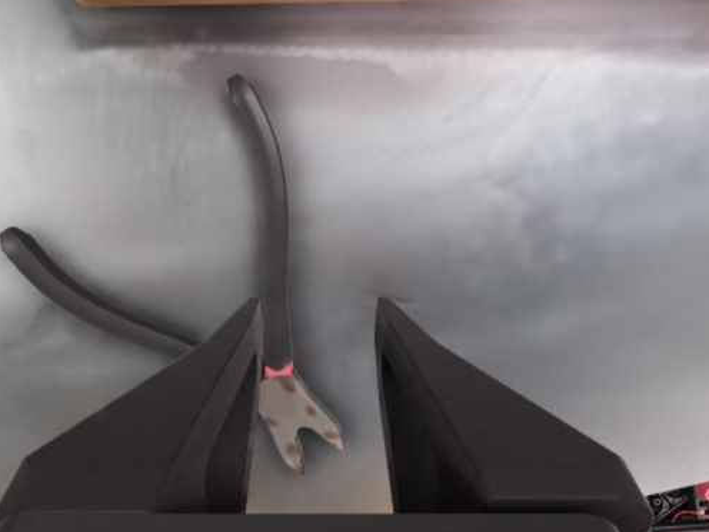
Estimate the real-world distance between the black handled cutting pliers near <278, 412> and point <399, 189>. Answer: 97 mm
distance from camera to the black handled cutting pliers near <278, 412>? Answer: 200 mm
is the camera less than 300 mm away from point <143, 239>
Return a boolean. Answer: true
